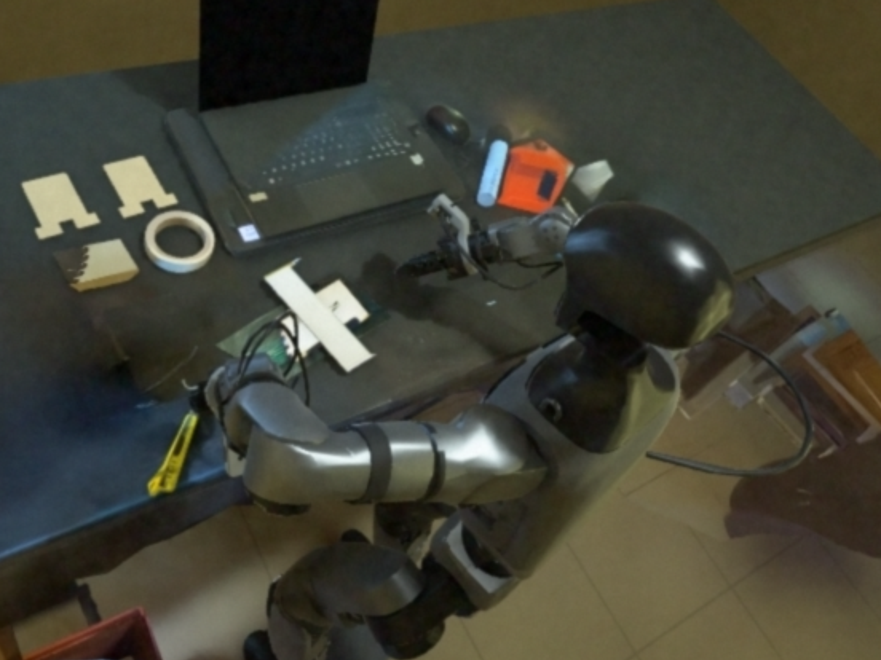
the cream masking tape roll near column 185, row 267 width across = 10 cm
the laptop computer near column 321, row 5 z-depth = 132 cm
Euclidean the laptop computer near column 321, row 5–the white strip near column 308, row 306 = 50 cm
